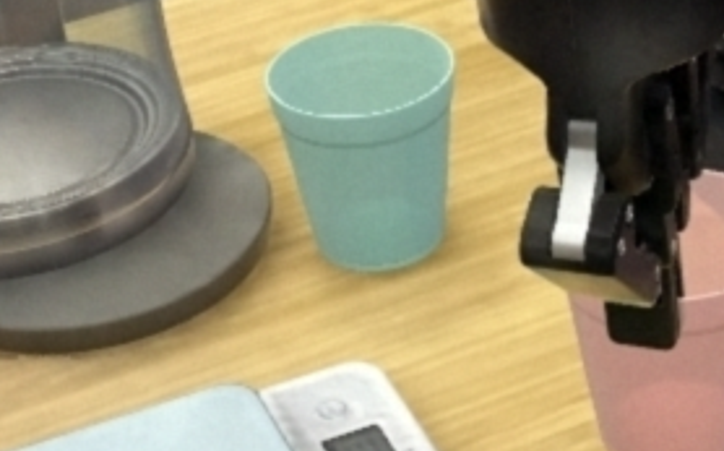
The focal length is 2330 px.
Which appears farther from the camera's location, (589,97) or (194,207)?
(194,207)

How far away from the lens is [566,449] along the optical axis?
0.86 m

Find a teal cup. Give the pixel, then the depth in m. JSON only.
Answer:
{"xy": [355, 199], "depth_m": 0.942}

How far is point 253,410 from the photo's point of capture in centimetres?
85.8

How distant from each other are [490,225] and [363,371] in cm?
13.0

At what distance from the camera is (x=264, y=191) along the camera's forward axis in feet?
3.29

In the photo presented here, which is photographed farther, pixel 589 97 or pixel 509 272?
pixel 509 272

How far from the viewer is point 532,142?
3.420 feet

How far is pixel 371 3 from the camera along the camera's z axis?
117.0 centimetres

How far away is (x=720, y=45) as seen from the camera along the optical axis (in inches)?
42.07

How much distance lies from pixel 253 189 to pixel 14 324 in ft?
0.42

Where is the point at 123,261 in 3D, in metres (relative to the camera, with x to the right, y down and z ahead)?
(-0.099, 0.015, 0.969)

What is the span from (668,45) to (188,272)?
379 mm

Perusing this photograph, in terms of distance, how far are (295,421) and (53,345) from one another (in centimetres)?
12.7

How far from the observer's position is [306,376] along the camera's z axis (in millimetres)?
887

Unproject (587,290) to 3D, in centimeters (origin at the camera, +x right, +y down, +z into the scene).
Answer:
(6.5, 1.9, 67.3)

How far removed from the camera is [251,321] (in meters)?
0.95

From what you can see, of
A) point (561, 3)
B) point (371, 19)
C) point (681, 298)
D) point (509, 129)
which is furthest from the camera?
point (371, 19)
